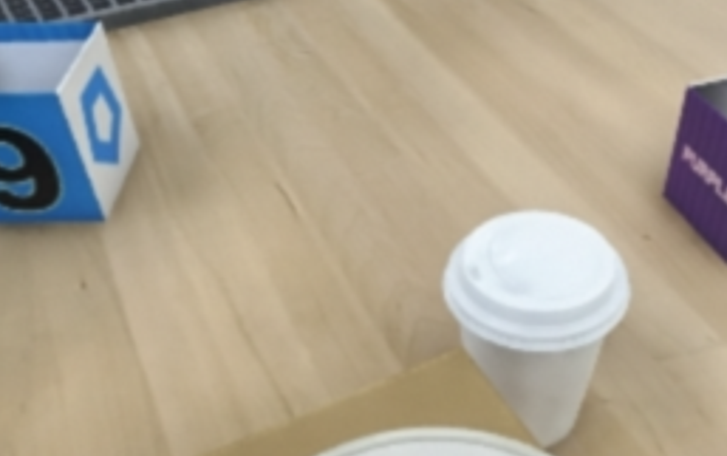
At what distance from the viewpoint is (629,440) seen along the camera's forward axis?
0.397 metres

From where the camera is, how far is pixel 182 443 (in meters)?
0.420

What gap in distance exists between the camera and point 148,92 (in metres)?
0.701

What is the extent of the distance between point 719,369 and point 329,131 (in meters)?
0.335

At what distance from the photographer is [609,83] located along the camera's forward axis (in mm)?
670

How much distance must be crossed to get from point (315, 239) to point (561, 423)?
0.708 feet

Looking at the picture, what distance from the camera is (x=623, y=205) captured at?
547 millimetres

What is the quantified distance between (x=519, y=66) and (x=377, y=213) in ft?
0.729

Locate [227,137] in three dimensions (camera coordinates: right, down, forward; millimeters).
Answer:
(-97, -63, 642)

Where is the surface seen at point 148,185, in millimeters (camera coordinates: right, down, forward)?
(-145, -26, 600)

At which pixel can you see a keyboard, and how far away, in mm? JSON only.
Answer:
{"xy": [91, 1], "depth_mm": 787}

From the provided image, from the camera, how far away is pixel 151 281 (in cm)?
52.0

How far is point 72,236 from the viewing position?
56.0cm

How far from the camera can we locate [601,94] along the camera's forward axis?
0.658 metres

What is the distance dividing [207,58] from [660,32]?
1.272ft
